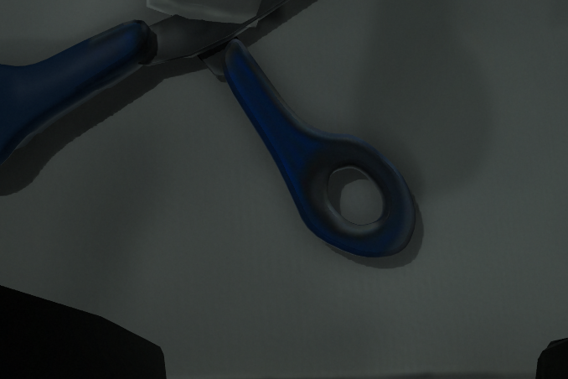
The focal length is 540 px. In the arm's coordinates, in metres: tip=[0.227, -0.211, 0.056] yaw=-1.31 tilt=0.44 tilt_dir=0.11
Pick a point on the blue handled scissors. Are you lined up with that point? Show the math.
Blue handled scissors: pixel (34, 90)
Spot straight below the gripper: (312, 271)
Offset right in the picture ≈ -0.097 m
Offset up in the picture ≈ 0.062 m
Picture right, in the arm's axes = (cos(yaw), sin(yaw)) = (cos(-1.31), sin(-1.31)) = (0.258, -0.966)
Picture up, in the arm's axes = (-sin(yaw), cos(yaw)) = (0.966, 0.258)
Move = offset right × picture right + offset up × picture up = -0.097 × (0.258, -0.966) + 0.062 × (0.966, 0.258) = (0.035, 0.110) m
Target = tip + move = (0.227, -0.211) + (0.035, 0.110) = (0.262, -0.101) m
Length of the move = √(0.035² + 0.110²) = 0.115 m
Lined up (within 0.02 m)? 0.115 ≥ 0.02, so no
